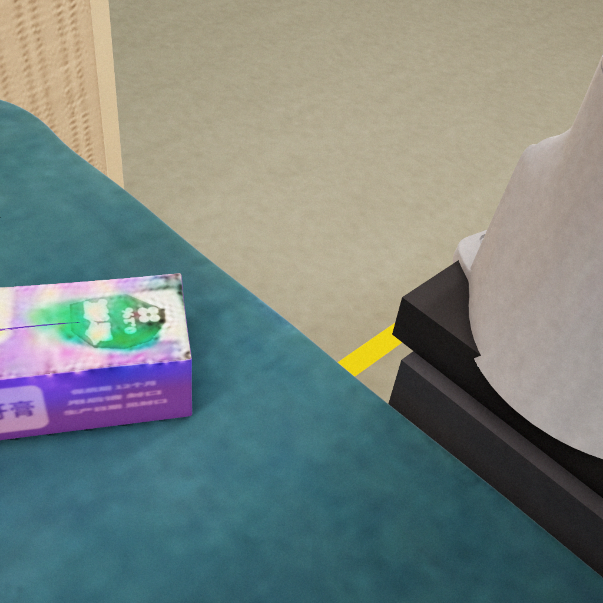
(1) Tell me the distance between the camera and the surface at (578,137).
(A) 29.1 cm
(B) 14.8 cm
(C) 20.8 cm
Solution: A
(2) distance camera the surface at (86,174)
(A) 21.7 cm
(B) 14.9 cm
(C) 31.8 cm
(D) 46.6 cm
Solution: D
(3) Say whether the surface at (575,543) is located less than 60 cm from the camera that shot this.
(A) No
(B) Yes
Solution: B
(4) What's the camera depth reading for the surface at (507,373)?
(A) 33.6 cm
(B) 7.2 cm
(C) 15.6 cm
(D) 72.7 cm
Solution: A
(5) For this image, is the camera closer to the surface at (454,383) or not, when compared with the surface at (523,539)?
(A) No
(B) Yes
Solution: A
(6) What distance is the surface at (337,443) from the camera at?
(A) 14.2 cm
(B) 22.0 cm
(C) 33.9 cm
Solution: C
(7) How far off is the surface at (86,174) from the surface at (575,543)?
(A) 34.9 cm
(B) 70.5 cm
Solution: A
